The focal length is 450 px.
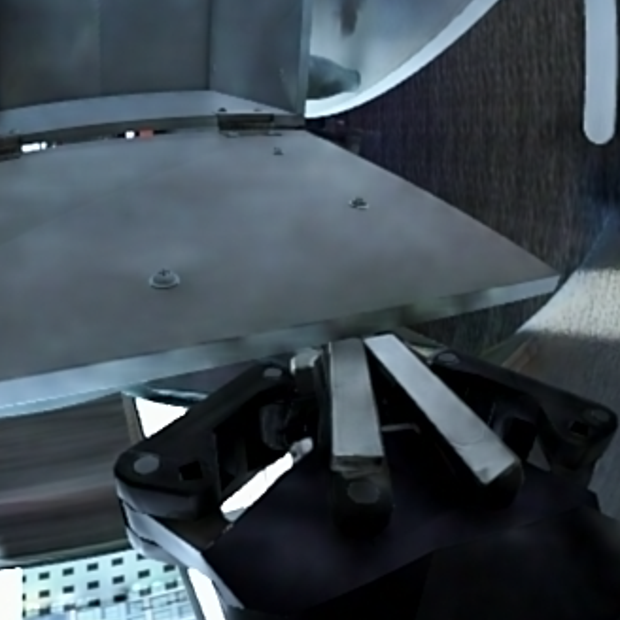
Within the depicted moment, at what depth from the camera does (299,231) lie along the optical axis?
0.169m

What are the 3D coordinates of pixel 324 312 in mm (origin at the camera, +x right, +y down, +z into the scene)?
(4, 1, 124)

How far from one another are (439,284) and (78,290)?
114mm

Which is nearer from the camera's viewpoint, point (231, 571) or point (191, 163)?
point (231, 571)

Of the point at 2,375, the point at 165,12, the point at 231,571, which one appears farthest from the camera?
the point at 165,12

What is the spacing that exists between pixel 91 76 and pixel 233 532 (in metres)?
0.570

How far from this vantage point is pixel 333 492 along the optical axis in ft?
0.245

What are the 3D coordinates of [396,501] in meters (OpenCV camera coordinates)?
(0.017, 0.037, 0.081)

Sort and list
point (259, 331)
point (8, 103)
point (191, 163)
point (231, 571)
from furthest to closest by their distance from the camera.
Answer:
point (8, 103) → point (191, 163) → point (259, 331) → point (231, 571)

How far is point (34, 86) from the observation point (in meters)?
0.431

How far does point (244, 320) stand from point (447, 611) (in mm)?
90

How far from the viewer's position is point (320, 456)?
92mm

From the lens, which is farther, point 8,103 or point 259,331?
point 8,103

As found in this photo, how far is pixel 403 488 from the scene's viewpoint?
0.084m

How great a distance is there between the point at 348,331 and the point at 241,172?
0.449 feet

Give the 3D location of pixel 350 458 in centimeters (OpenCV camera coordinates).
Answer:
(0.7, 2.4, 7.0)

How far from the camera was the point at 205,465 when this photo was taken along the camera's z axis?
0.084m

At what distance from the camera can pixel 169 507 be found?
0.258 ft

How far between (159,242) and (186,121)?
196 millimetres

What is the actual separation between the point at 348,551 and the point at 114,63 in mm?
584

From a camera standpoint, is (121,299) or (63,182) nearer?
(121,299)

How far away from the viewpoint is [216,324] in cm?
11.4

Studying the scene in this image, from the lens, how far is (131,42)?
461 millimetres
